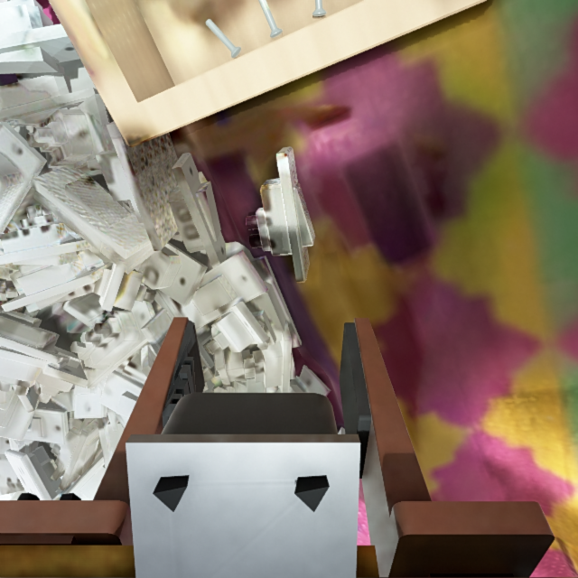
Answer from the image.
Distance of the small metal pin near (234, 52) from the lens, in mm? 178
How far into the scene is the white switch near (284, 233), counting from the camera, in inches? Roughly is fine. 8
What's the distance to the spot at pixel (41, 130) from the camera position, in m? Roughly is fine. 0.19
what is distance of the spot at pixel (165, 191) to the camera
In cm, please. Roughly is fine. 21
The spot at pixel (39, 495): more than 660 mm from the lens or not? No
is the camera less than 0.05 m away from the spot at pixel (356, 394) No
